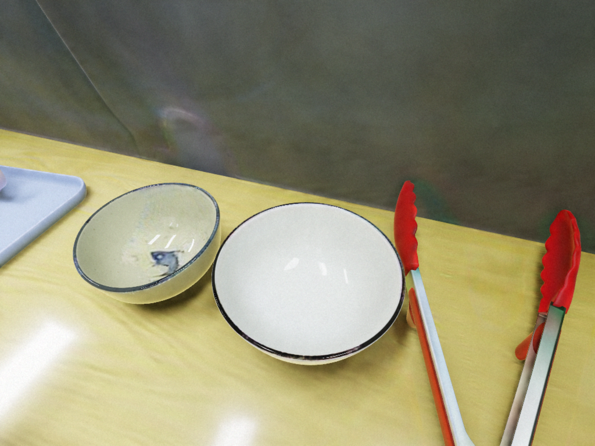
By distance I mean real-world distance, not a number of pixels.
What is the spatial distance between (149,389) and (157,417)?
20 mm

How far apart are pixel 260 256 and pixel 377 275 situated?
9.6cm

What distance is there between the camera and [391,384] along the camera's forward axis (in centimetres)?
19.2

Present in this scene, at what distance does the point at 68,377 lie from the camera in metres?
0.20

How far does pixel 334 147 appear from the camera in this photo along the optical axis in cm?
28.8

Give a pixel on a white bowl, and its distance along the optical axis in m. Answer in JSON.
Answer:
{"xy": [333, 255], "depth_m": 0.244}

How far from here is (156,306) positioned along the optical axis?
24.0 cm

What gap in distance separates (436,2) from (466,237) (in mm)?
213

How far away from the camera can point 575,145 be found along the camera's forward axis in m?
0.20

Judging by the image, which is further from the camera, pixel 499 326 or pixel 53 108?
pixel 53 108

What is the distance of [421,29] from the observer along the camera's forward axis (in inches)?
6.78

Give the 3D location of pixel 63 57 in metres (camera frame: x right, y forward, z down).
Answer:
(-0.249, 0.296, -0.176)

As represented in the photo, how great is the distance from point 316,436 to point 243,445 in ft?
0.15

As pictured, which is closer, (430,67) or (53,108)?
(430,67)

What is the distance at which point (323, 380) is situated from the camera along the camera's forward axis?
0.641ft

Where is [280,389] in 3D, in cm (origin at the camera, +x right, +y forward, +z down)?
(-1.2, 19.2, 11.5)

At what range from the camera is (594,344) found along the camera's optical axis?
20.8 centimetres

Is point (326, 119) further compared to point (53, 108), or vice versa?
point (53, 108)
